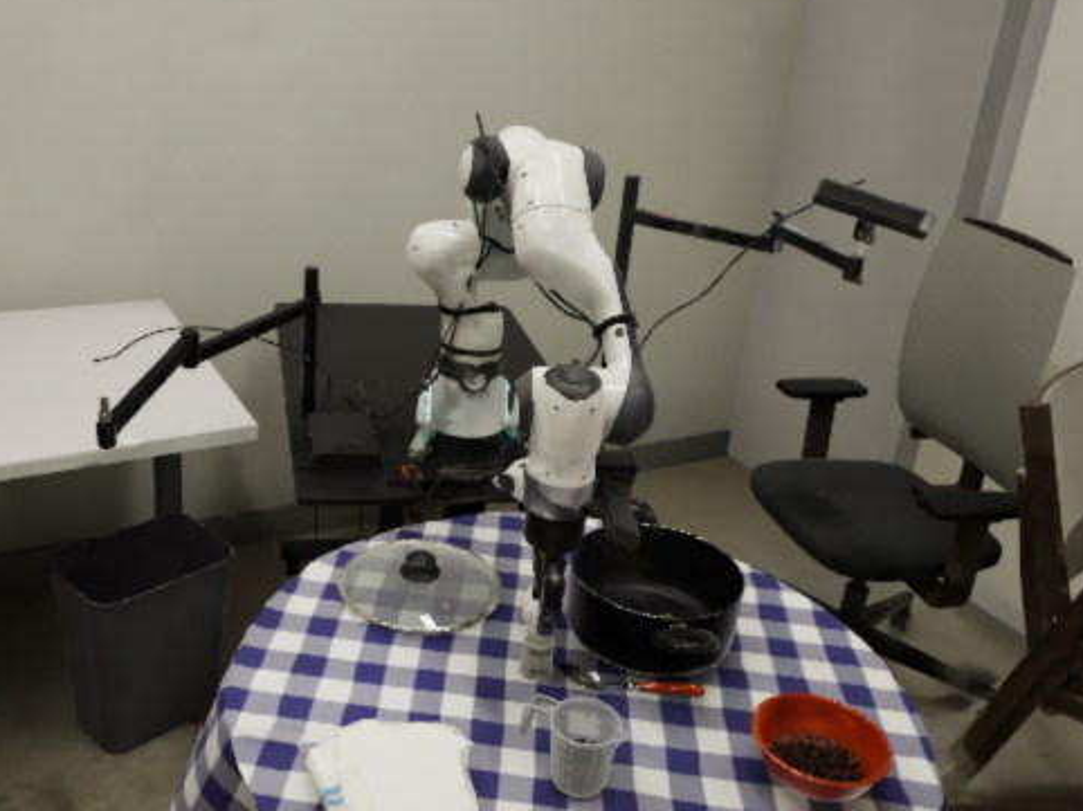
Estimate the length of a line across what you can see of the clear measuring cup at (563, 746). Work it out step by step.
Physical span: about 9.8 cm
Edge pixels: (550, 777), (586, 699)
Span in the image = sqrt((586 - 550)^2 + (777 - 699)^2) = 86 px
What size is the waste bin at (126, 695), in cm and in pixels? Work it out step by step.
Physical span: about 44.4 cm
Edge pixels: (134, 525), (172, 729)
Span in the image = sqrt((172 - 134)^2 + (729 - 525)^2) = 208 px
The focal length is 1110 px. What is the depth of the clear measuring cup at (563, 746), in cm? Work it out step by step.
Distance from the camera = focal length * physical span / span in the image = 1110 * 9.8 / 86 = 126.5 cm
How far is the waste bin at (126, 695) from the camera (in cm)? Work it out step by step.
Distance from the camera = focal length * physical span / span in the image = 1110 * 44.4 / 208 = 236.9 cm
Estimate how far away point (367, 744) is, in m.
1.271
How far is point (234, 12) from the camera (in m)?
2.566
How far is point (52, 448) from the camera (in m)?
1.963
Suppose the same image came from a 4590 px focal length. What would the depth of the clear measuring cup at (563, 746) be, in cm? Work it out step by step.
Distance from the camera = focal length * physical span / span in the image = 4590 * 9.8 / 86 = 523.0 cm
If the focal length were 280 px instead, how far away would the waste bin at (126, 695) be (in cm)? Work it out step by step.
Distance from the camera = focal length * physical span / span in the image = 280 * 44.4 / 208 = 59.8 cm
